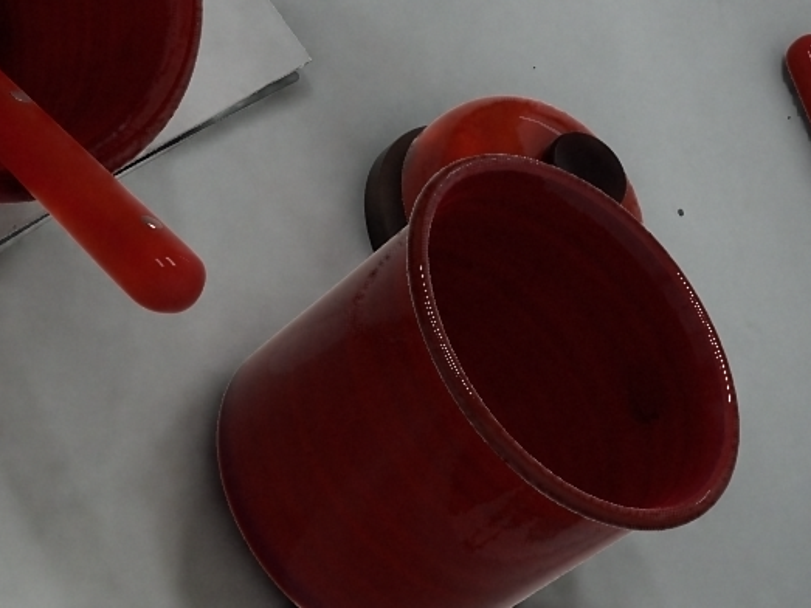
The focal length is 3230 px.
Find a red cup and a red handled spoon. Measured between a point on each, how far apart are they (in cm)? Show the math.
Red cup: at (346, 483), depth: about 68.4 cm
Red handled spoon: at (144, 252), depth: about 60.0 cm
Offset across the image: about 6.8 cm
Depth offset = 68.4 - 60.0 = 8.4 cm
Straight-line distance = sqrt(offset across the image^2 + depth offset^2) = sqrt(6.8^2 + 8.4^2) = 10.8 cm
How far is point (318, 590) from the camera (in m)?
0.70
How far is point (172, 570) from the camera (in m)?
0.69
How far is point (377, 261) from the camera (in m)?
0.69
